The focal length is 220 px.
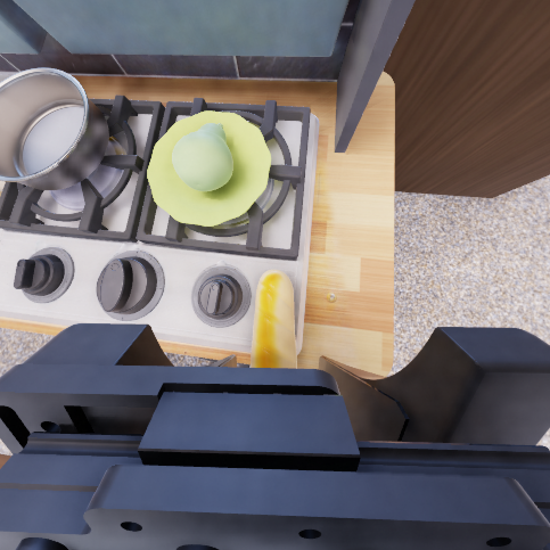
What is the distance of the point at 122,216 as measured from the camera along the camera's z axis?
18.1cm

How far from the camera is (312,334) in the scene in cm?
19.0

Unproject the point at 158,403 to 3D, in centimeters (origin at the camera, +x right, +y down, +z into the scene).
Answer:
(-1.8, 1.9, 3.6)

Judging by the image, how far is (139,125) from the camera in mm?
182

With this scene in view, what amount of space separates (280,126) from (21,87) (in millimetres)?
219

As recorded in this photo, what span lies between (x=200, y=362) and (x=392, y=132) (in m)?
0.748

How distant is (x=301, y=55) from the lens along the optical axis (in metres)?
0.144

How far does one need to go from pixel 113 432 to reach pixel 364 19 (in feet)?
0.739

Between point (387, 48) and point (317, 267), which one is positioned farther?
point (317, 267)

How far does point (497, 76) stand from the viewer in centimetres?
30.4

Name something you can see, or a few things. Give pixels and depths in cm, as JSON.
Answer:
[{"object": "green pear", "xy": [191, 163], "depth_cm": 12.1}, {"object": "stove knob", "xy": [124, 293], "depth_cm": 16.1}, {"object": "yellow bread", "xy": [278, 305], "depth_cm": 15.4}]

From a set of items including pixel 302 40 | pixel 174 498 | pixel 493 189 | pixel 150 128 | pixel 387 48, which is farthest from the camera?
pixel 493 189

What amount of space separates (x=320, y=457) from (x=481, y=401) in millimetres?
37

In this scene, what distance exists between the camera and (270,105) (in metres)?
0.161

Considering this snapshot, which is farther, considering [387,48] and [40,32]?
[40,32]

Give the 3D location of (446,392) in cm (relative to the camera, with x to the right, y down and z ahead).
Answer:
(3.6, 2.3, 5.2)

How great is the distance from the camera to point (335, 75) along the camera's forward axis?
0.185m

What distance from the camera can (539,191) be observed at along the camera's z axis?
71.0 centimetres
